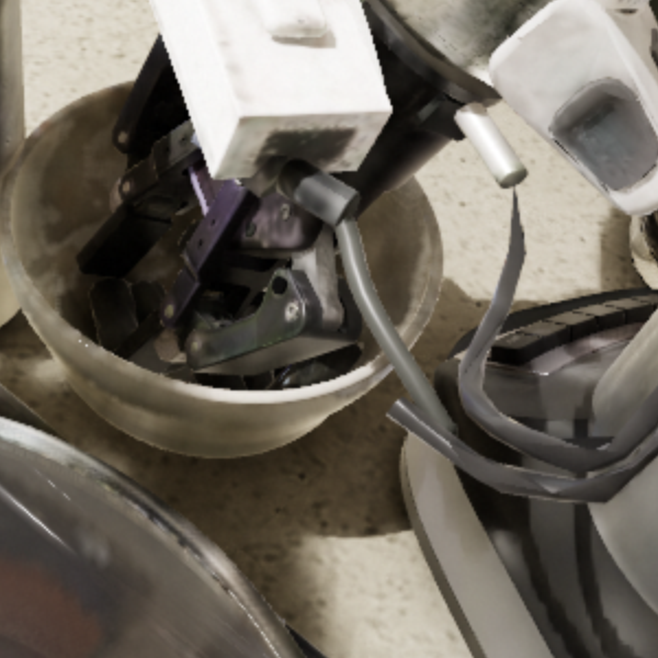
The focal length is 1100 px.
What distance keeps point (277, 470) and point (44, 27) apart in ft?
0.93

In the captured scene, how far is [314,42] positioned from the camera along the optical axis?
0.805 feet

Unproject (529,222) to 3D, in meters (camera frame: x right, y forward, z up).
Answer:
(0.098, 0.545, 0.051)

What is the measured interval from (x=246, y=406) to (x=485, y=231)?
0.741 feet

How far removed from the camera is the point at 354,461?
1.427ft

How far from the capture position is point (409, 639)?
0.39m

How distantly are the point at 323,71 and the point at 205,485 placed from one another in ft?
0.70

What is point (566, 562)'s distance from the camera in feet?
1.06

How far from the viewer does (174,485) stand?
41.3 cm

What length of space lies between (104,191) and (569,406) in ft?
0.69

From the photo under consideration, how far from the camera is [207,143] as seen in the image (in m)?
0.24

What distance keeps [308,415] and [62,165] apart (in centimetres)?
14.4

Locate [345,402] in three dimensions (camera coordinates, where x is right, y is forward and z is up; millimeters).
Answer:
(6, 368, -25)

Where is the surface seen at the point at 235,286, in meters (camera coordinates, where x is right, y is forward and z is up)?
(-0.033, 0.393, 0.015)

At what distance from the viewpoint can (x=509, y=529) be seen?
348 mm

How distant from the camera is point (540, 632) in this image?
13.29 inches

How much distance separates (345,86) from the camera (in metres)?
0.24

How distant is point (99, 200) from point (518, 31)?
0.688 ft
